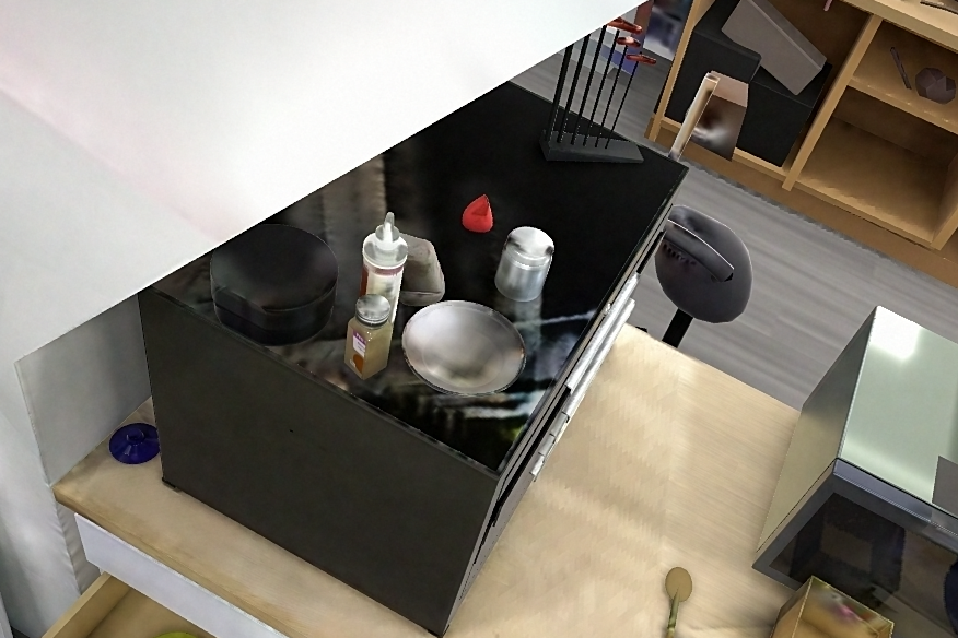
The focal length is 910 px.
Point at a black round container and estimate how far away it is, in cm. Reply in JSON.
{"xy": [288, 266], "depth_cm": 97.7}
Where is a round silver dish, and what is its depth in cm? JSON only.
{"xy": [465, 352], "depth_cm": 102.8}
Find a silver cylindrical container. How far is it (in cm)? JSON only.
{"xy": [525, 281], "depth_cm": 108.9}
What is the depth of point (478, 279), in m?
1.13
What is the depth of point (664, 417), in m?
1.60
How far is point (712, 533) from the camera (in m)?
1.46
